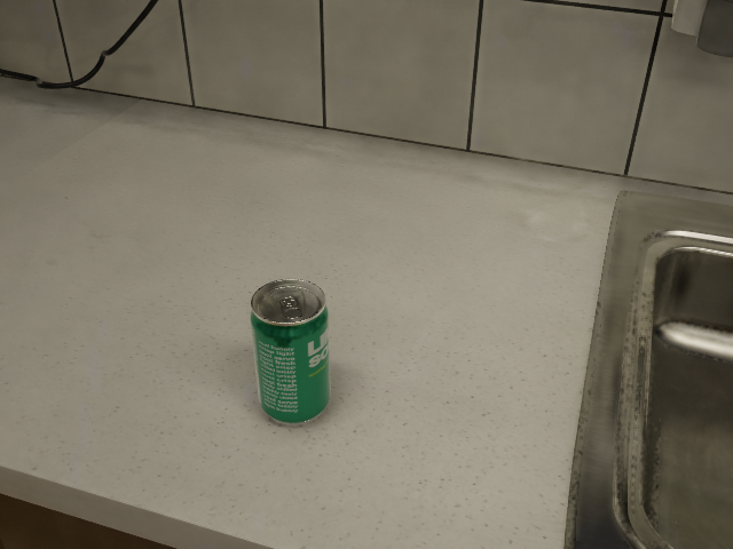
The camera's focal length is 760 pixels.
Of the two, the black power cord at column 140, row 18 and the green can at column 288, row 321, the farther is the black power cord.
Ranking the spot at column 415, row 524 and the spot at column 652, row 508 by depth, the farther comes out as the spot at column 652, row 508.
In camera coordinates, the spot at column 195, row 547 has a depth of 0.541 meters.
